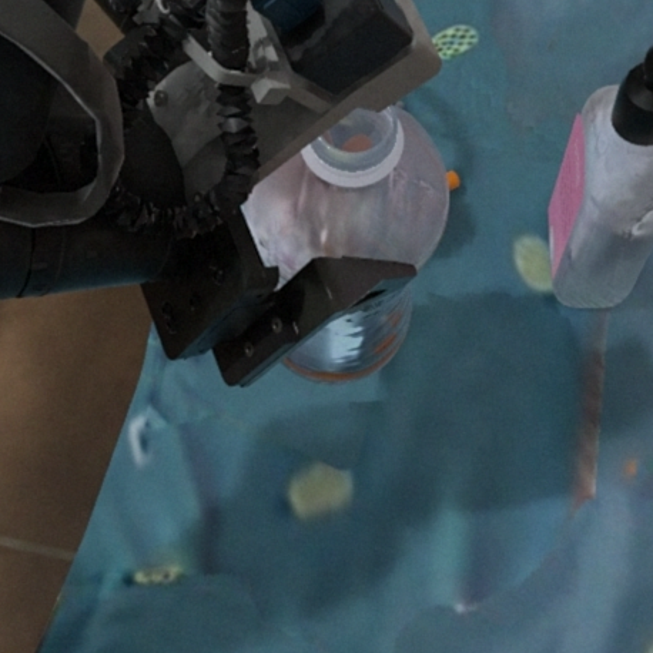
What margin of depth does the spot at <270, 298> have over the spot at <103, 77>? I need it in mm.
94 millimetres
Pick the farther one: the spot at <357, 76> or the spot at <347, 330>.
The spot at <347, 330>
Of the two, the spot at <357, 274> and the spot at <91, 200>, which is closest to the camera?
The spot at <91, 200>
